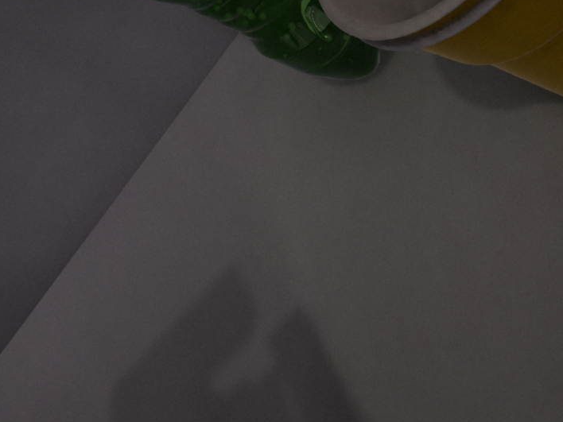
is the surface at (100,73) closer than 20cm to the camera
(yes/no) -> No.
In this picture, how far from the camera is the surface at (483,200) (cm)? No need to be exact. Number only. -> 28
Please report the distance between the lens and the surface at (244,418). Answer in cm. No need to be exact. Number only. -> 34
Give me the range from the camera to the surface at (8,17). Answer in cm. No need to be exact. Number only. -> 38
